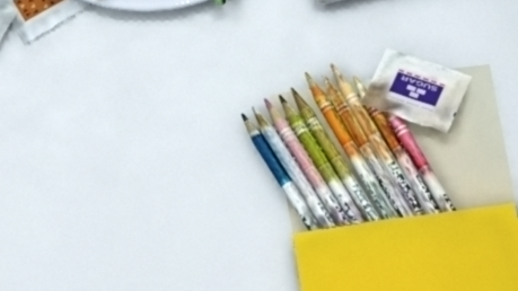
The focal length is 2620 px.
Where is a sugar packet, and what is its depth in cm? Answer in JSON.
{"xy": [436, 89], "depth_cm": 144.0}
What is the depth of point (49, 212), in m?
1.45
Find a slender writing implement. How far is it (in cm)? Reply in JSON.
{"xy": [371, 182], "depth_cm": 142.4}
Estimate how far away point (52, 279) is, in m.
1.43
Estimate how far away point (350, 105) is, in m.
1.44
